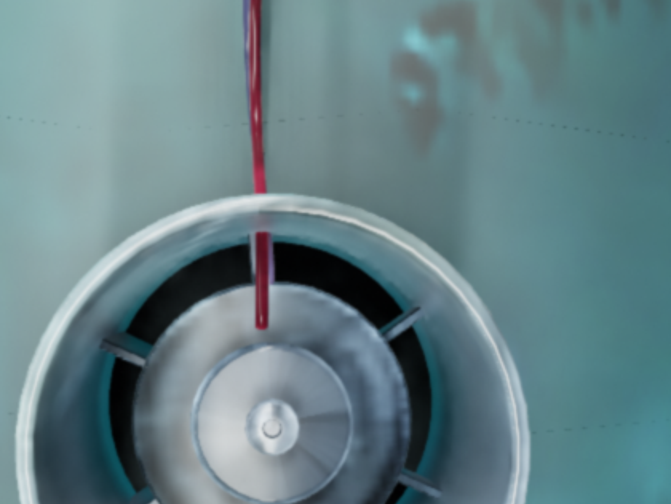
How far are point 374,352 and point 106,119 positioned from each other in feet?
0.189

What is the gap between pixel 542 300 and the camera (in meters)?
0.156

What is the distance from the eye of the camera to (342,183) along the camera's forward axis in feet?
0.507

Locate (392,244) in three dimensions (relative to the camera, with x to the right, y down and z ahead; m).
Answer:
(0.006, -0.001, 0.101)

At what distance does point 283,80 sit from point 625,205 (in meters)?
0.056

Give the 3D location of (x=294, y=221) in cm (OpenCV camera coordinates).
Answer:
(-0.5, -0.3, 10.9)

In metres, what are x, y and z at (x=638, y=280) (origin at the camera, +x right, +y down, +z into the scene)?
(0.046, 0.005, 0.157)

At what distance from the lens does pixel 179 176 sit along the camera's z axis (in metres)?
0.153

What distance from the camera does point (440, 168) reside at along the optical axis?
0.511 feet

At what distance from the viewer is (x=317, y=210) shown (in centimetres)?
10.1

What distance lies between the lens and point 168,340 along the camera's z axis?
0.125 metres

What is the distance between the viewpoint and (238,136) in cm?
15.4

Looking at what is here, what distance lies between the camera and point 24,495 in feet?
0.319

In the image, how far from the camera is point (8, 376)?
149mm

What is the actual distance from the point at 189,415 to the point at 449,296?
0.040m
